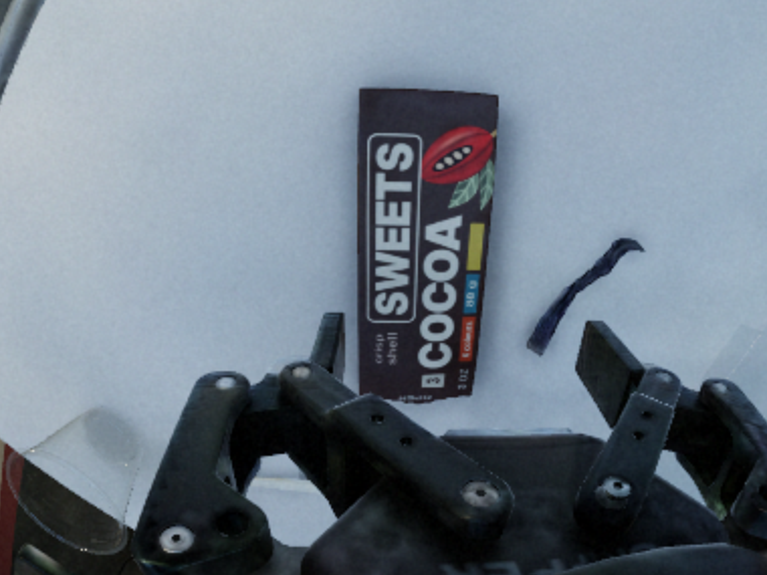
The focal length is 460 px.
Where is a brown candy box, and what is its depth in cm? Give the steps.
Pixel: (412, 261)
Endpoints: (357, 243), (488, 248)
Apparent size = √((488 − 357)² + (248 − 243)²) = 131 px
Actual size ≈ 6.4 cm
Distance = focal length × actual size / apparent size = 460 × 6.4 / 131 = 22.5 cm
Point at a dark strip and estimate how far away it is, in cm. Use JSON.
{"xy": [545, 323], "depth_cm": 25.3}
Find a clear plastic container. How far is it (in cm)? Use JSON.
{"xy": [105, 448], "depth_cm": 25.1}
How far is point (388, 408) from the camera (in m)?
0.093
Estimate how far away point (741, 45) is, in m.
0.182
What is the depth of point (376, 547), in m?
0.069
